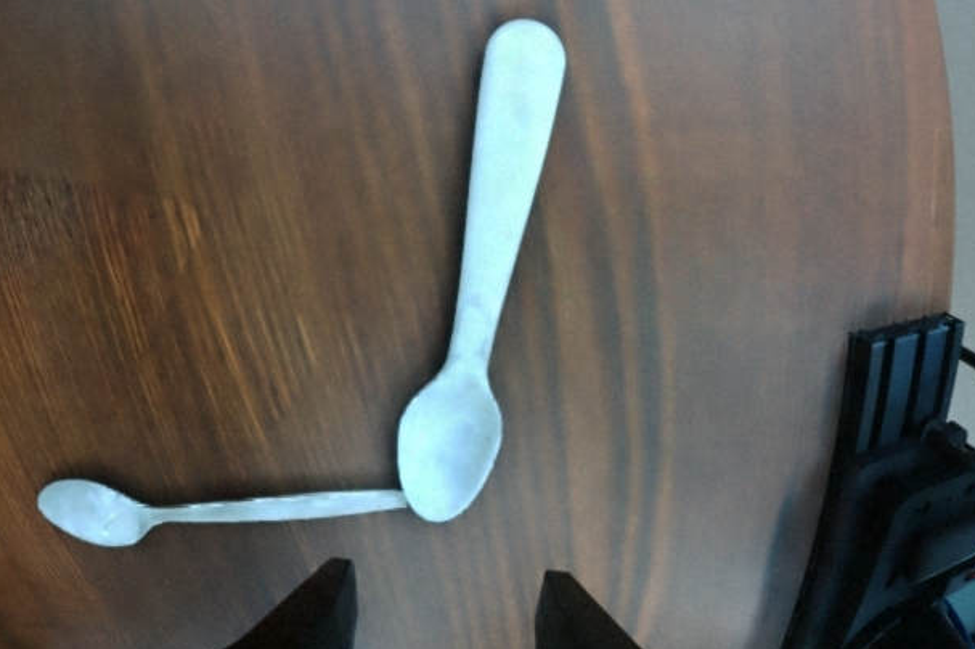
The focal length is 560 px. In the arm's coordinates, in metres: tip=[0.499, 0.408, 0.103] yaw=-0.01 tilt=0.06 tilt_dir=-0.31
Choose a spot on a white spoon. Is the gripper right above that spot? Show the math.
White spoon: at (518, 138)
Spot straight below the gripper: (440, 390)
Offset right in the image ≈ 0.019 m
Offset up in the image ≈ 0.075 m
Image right, in the arm's axes = (cos(yaw), sin(yaw)) = (cos(-0.01), sin(-0.01)) = (1.000, -0.010)
Image up, in the arm's axes = (-sin(yaw), cos(yaw)) = (0.010, 1.000)
Move = offset right × image right + offset up × image up = 0.019 × (1.000, -0.010) + 0.075 × (0.010, 1.000) = (0.020, 0.075) m
Goal = tip + move = (0.499, 0.408) + (0.020, 0.075) = (0.519, 0.483) m
Length of the move = √(0.020² + 0.075²) = 0.078 m
Lined up (within 0.02 m)? 0.078 ≥ 0.02, so no
